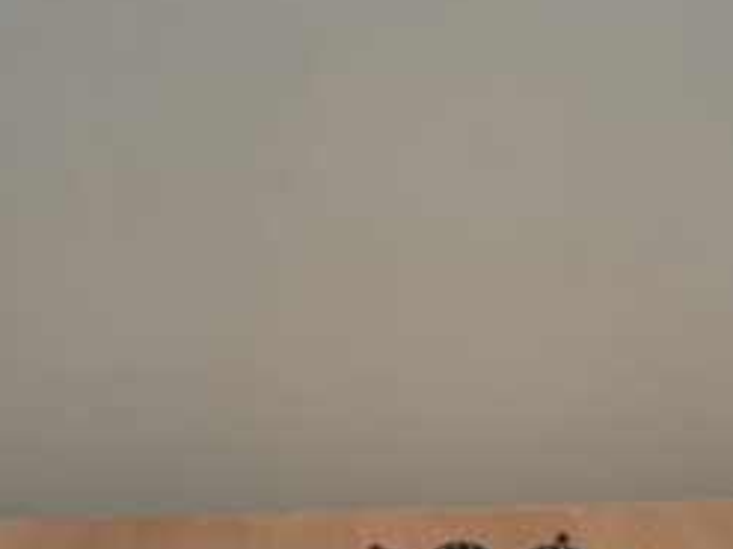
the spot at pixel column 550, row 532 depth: 501 millimeters
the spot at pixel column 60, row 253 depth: 518 millimeters
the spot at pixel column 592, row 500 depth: 535 millimeters
